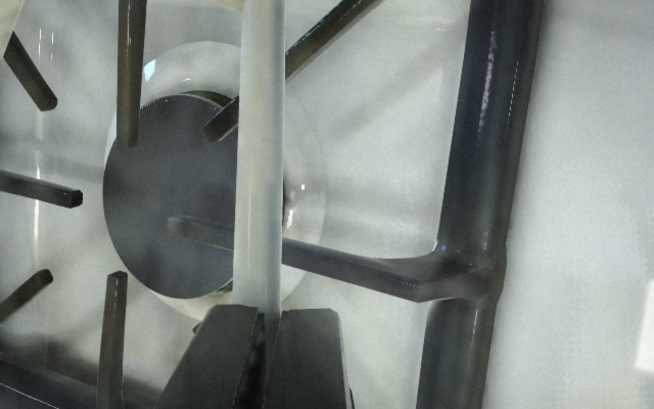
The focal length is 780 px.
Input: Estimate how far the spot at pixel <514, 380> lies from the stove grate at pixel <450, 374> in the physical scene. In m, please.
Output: 0.020
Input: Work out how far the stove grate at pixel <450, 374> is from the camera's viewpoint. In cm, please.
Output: 24.0
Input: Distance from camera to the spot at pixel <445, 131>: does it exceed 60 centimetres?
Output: No.
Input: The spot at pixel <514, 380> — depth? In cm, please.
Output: 24.0
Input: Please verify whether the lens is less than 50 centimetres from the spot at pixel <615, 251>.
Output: Yes.
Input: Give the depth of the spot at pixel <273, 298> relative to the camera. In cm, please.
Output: 9.3
